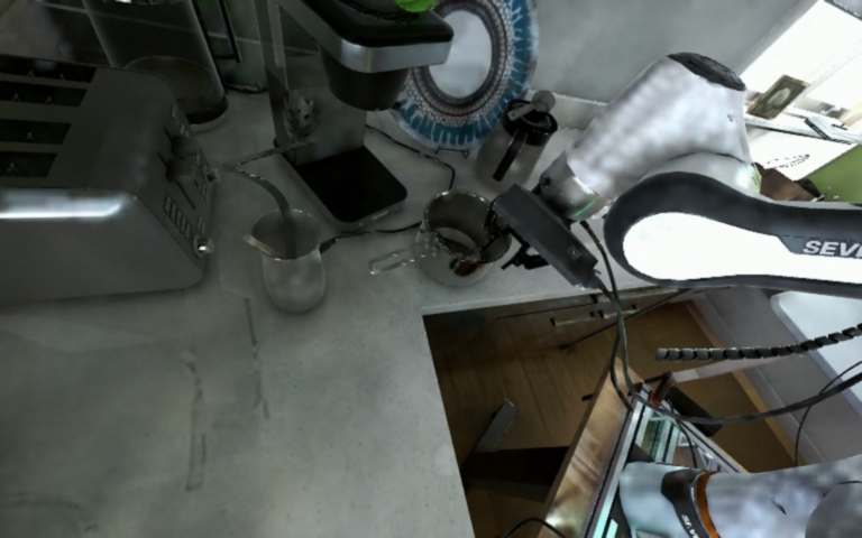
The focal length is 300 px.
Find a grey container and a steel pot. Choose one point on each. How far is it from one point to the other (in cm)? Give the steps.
Grey container: pixel (292, 291), depth ~ 42.3 cm
Steel pot: pixel (441, 216), depth ~ 64.6 cm
Gap across the image ~ 26.2 cm
Depth gap = 64.6 - 42.3 = 22.3 cm
Straight-line distance = sqrt(gap across the image**2 + depth gap**2) = sqrt(26.2**2 + 22.3**2) = 34.4 cm
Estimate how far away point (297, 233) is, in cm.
43.1
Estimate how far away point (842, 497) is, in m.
0.347
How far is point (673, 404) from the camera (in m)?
0.763
